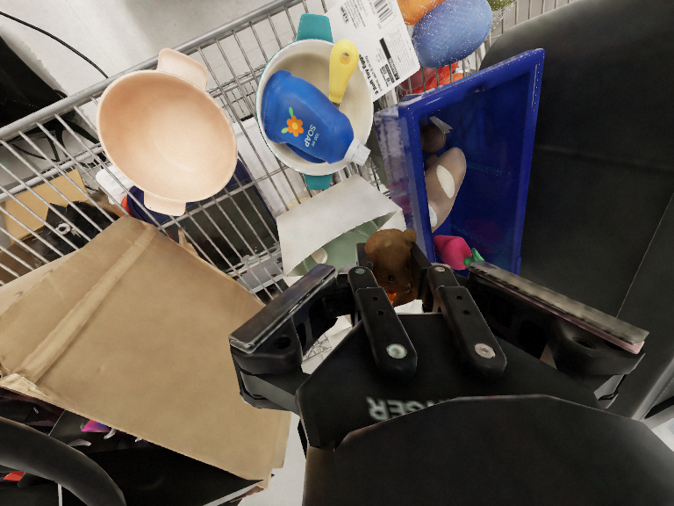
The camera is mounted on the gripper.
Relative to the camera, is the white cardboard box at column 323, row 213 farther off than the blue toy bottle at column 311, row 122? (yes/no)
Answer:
Yes
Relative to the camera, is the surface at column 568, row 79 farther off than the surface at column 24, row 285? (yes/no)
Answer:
No
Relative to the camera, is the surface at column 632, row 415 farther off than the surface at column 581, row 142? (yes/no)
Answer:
Yes
